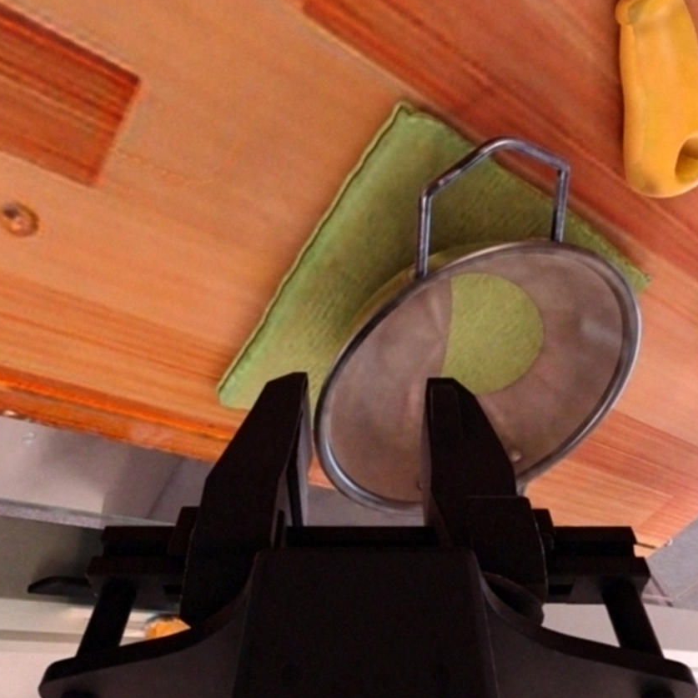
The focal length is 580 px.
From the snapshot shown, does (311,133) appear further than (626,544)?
Yes

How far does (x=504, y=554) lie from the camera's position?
9.9cm

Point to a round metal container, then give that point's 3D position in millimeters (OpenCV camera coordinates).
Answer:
(542,406), at (65, 19, 194)

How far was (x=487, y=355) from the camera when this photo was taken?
0.625 ft

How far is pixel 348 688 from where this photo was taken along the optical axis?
0.202 feet

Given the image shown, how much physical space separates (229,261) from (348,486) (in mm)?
71

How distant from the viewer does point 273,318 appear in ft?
0.549

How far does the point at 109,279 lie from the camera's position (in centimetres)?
15.6

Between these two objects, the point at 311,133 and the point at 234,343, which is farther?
the point at 234,343

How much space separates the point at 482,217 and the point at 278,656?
0.126 metres

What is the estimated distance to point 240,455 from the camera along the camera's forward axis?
11.5cm

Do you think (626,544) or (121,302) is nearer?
(626,544)

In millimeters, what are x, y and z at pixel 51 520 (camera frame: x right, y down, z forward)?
(-498, 286, 1012)

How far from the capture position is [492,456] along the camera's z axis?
0.117m

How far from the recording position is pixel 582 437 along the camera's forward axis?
18.5 cm

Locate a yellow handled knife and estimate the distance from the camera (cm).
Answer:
[675, 89], 13.7 cm

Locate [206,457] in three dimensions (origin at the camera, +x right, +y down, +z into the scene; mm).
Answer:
(-49, 37, 205)

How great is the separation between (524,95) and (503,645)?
0.416ft

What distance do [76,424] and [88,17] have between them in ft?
0.382
